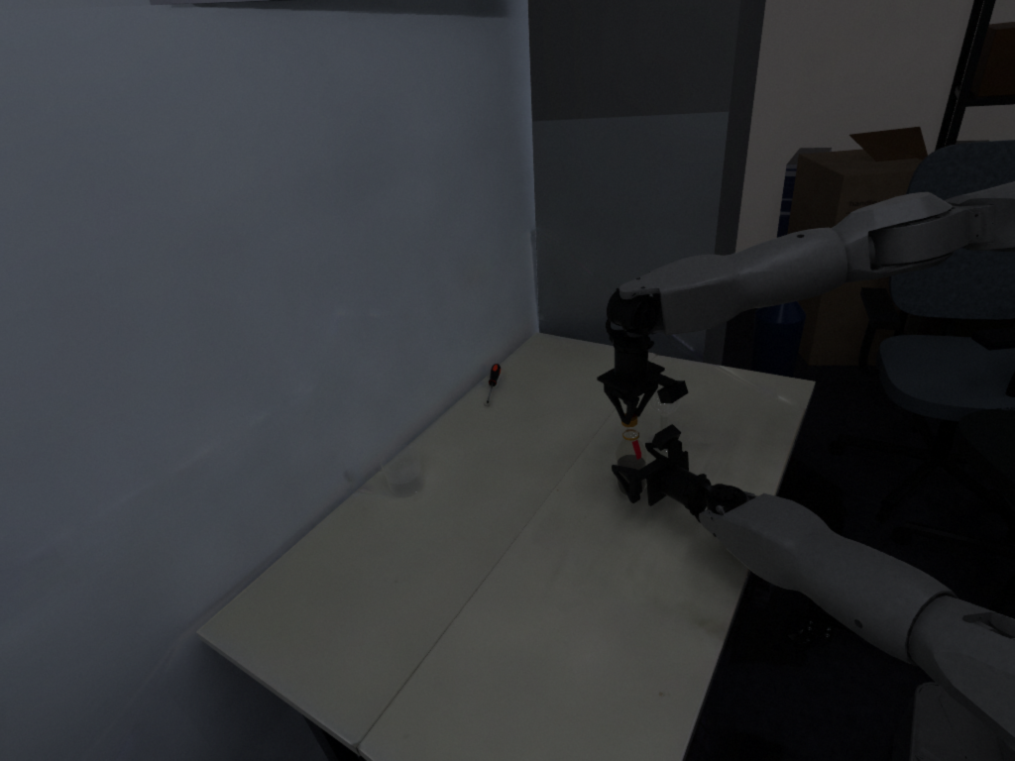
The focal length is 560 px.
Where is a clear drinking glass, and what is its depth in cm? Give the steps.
Pixel: (394, 465)
Opposite edges: (397, 447), (407, 496)
Apparent size = √((407 - 397)² + (496 - 447)²) = 50 px
Physical size ≈ 11.0 cm
Depth = focal length × physical size / apparent size = 560 × 11.0 / 50 = 123.2 cm
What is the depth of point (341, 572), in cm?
103.9
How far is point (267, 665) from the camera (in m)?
0.894
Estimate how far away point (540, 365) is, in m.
1.604
